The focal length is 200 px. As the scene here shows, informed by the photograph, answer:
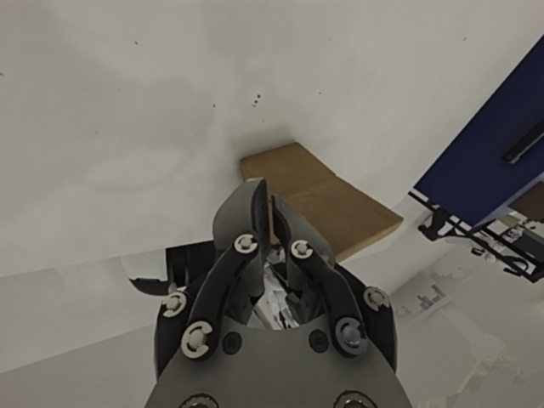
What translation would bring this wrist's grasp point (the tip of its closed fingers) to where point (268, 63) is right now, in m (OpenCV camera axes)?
(-0.003, -0.125, 0.053)

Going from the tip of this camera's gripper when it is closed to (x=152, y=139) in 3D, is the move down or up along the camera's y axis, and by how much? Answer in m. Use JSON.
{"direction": "up", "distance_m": 0.055}

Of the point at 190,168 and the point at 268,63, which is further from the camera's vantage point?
the point at 190,168

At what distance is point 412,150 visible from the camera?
0.413m

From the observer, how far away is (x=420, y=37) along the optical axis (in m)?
0.240

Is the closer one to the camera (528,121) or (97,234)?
(97,234)

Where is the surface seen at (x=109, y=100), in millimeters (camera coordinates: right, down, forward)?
(-123, -78, 150)

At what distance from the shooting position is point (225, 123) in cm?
20.1

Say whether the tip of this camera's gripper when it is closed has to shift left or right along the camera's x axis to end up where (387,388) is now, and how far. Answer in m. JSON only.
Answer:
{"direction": "right", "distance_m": 0.030}

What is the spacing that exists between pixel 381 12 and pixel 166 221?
1.065 feet

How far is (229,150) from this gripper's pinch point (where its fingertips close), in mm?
118

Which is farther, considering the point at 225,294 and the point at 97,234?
the point at 97,234

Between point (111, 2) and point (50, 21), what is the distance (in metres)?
0.036

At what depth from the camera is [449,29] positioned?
0.823ft

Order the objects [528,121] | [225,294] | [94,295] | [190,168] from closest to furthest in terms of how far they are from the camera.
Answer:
[225,294], [190,168], [528,121], [94,295]

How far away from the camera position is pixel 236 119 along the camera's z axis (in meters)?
0.203

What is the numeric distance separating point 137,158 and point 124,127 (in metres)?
0.029

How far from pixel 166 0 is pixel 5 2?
81mm

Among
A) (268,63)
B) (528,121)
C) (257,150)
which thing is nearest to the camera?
(268,63)

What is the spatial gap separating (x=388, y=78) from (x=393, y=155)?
0.174 m

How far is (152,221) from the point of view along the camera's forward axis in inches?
9.34

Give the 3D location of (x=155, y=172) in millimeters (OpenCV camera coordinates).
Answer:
(-117, -31, 201)

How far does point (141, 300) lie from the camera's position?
4.971 ft

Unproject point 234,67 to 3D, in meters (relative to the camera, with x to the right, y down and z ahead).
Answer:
(-0.033, -0.118, 0.173)

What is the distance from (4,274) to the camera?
7.83 inches

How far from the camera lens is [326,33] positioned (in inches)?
7.43
